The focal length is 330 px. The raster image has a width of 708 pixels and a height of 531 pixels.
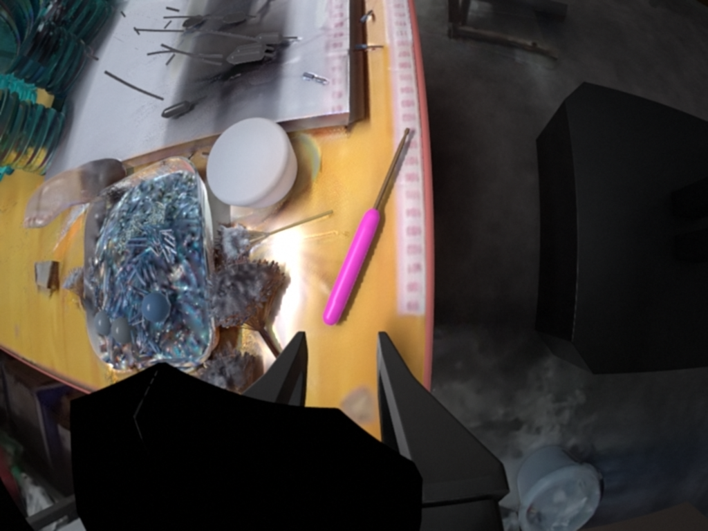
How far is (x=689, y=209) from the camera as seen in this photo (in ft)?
1.349

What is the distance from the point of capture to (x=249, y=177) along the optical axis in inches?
6.65

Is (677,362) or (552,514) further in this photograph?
(552,514)

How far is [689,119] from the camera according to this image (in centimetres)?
45.7

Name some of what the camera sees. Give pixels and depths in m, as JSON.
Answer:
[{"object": "small gray block", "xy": [43, 276], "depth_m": 0.226}, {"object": "pale blue bucket", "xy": [552, 495], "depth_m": 0.577}]

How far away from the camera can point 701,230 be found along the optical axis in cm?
37.8

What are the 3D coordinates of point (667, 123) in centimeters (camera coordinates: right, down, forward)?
(72.2, -32.7, 47.4)

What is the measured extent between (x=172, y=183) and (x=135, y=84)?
0.396 ft

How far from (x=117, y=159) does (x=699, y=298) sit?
973mm

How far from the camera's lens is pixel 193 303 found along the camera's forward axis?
0.601 feet

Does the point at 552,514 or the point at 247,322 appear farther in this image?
the point at 552,514

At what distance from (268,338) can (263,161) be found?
0.098 meters

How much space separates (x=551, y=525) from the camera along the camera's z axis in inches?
21.99

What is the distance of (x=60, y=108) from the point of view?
0.810 ft

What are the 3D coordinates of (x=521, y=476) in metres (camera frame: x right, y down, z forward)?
(0.440, 0.552, 0.676)

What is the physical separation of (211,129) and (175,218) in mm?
62

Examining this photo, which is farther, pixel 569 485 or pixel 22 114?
pixel 569 485

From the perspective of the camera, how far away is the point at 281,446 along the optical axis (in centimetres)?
1.6
